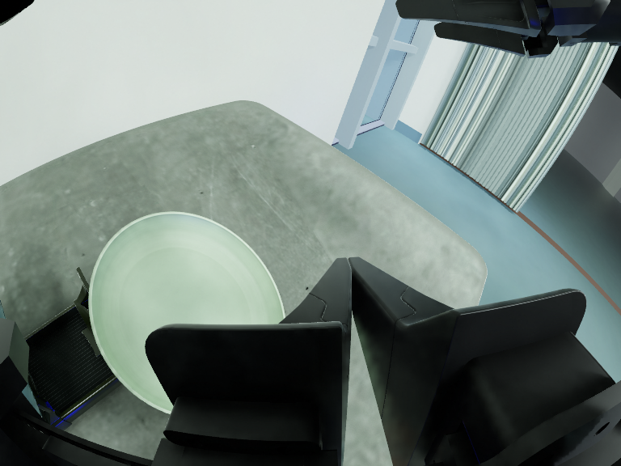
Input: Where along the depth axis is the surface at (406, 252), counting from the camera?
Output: ~51.7 centimetres
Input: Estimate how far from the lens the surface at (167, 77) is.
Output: ~55.1 centimetres
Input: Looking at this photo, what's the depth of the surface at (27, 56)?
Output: ~27.1 centimetres
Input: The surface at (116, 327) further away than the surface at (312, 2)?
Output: no
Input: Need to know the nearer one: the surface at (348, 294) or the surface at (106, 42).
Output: the surface at (348, 294)
